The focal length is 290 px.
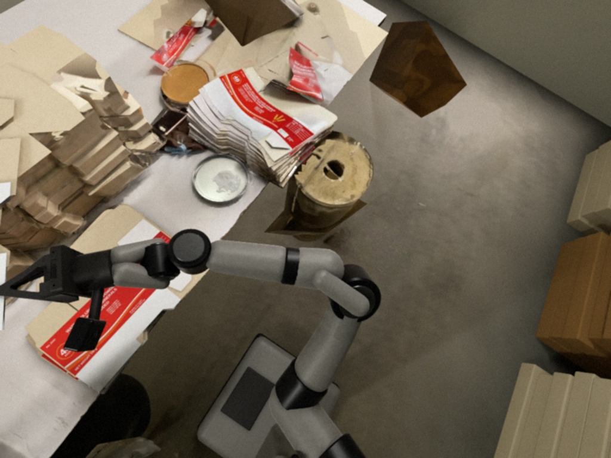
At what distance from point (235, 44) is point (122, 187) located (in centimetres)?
61.1

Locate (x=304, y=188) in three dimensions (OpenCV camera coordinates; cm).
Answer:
(-0.6, -17.1, 120.2)

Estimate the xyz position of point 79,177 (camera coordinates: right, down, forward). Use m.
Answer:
(-0.486, -0.111, 0.615)

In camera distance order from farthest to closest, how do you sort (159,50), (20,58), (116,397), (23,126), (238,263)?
(116,397)
(159,50)
(20,58)
(23,126)
(238,263)

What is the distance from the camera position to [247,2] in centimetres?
89.4

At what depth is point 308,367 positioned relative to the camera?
1.720ft

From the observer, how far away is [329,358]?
1.681 ft

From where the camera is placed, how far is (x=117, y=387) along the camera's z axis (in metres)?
1.144

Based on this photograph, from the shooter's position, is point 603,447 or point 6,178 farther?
point 603,447

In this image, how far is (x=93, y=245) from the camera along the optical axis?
0.661 metres

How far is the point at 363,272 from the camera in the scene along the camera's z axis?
510mm

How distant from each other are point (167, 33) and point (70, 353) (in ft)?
3.124

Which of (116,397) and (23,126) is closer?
(23,126)

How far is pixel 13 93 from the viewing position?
52.3 cm

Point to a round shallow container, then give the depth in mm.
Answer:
[210, 172], 794 mm

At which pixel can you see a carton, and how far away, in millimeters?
(53, 107), 526 millimeters

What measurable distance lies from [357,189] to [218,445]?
1208mm

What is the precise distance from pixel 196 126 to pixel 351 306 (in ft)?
2.125

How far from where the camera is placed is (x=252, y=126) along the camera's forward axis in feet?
2.658
